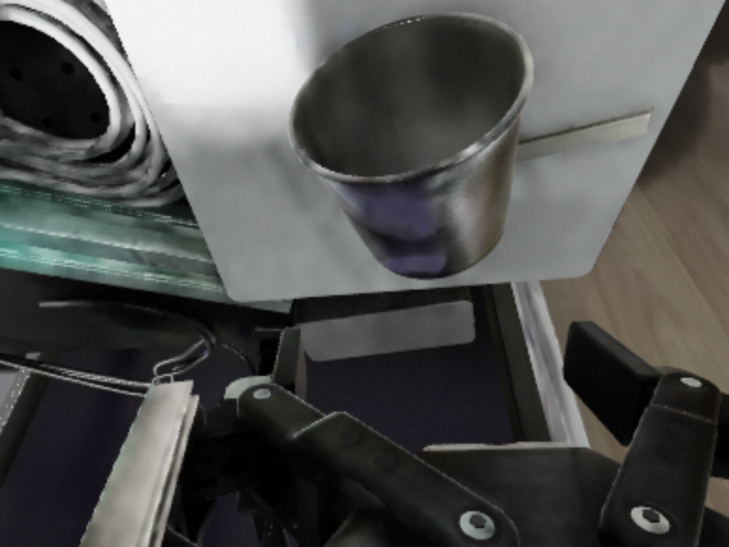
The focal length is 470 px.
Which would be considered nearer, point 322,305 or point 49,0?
point 49,0

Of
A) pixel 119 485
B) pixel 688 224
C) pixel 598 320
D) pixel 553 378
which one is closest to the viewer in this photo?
pixel 119 485

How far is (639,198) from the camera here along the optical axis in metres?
0.579

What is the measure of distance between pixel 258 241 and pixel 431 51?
0.117m

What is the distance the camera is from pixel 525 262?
25.7 centimetres

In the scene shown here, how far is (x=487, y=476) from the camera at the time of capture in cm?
8.8

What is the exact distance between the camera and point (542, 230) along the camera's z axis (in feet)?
0.788

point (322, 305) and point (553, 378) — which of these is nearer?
point (322, 305)

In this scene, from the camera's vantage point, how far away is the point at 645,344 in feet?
1.837

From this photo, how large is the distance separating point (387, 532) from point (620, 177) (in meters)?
0.199

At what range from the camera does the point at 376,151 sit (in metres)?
0.192

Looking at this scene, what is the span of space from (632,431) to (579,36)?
13.1 cm

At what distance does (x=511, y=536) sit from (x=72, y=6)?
0.726 feet

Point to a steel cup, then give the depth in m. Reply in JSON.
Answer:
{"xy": [442, 91], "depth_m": 0.176}

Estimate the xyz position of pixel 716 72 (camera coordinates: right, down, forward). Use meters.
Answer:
(0.325, -0.186, 0.464)

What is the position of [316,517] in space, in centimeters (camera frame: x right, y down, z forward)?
(-1.0, 4.8, 9.1)

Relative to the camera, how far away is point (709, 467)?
0.083 m

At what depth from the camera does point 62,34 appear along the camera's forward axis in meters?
0.190
